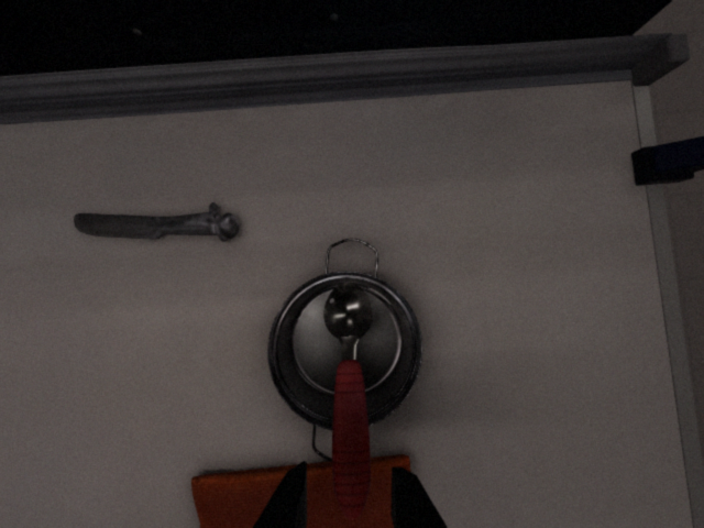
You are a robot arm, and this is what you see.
Range to the grey knife @ (157, 228) (metres)? Round it. Digits only.
0.20
Depth to the red handled utensil @ (350, 439), please. In metres, please. Round it. Digits only.
0.16
Guess how far the surface at (318, 418) is from the lens. In metres, please. Round it. Digits only.
0.17
